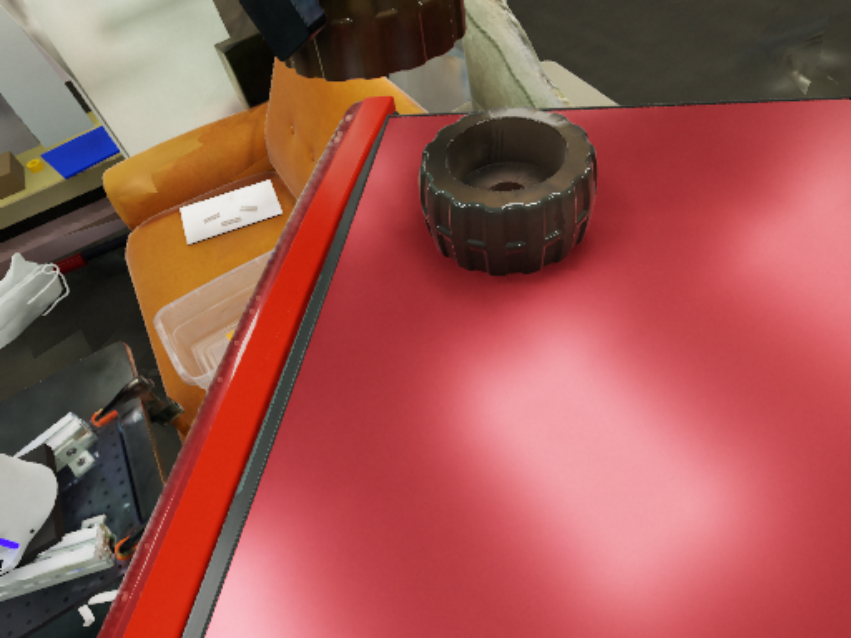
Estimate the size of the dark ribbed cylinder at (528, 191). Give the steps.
Physical size ≈ 5.8 cm
Edges: (418, 191), (596, 191)
Size in the image = 596 - 418 = 178 px
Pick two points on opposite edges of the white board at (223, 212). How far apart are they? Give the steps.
Physical size ≈ 29.5 cm
Edges: (184, 226), (275, 196)
Size in the image = √((275 - 184)² + (226 - 196)²) = 96 px
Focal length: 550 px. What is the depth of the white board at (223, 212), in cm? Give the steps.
Distance = focal length · physical size / size in the image = 550 · 29.5 / 96 = 169.0 cm
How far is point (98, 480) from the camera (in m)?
0.863
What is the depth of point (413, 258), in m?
0.200
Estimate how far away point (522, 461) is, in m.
0.147
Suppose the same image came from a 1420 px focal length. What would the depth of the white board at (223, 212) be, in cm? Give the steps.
Distance = focal length · physical size / size in the image = 1420 · 29.5 / 96 = 436.4 cm
